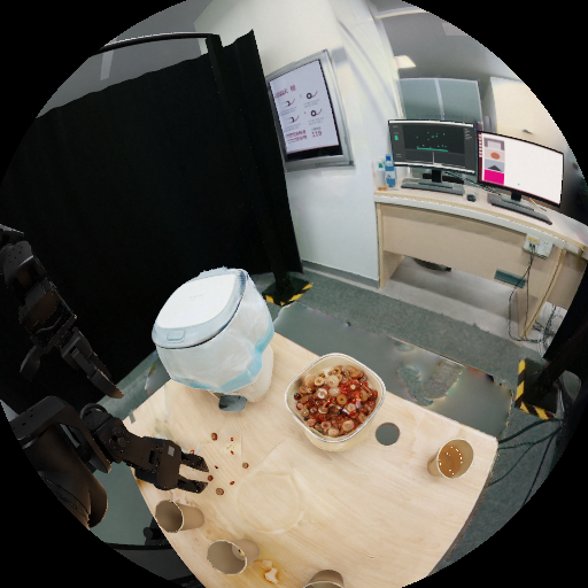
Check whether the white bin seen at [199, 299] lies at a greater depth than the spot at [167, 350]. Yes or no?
Yes.
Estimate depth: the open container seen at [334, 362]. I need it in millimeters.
373
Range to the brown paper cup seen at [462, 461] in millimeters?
206
